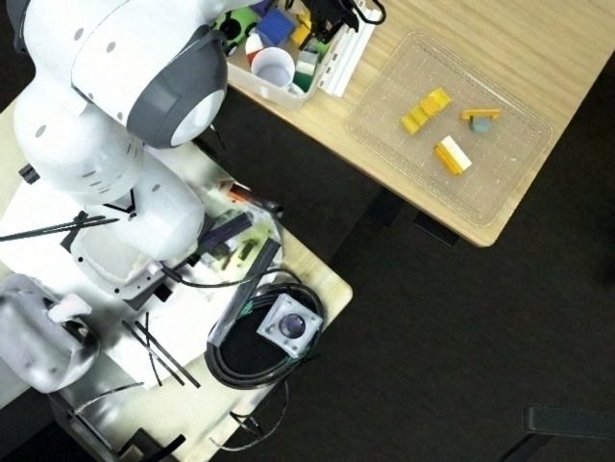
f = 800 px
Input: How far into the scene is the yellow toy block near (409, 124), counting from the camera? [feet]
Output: It's 4.6 feet away.
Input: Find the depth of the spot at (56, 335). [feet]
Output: It's roughly 4.1 feet from the lens.
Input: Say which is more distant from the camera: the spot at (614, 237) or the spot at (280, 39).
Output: Farther: the spot at (614, 237)
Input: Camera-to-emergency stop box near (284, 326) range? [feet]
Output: That's 4.1 feet.
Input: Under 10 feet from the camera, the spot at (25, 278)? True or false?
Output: true
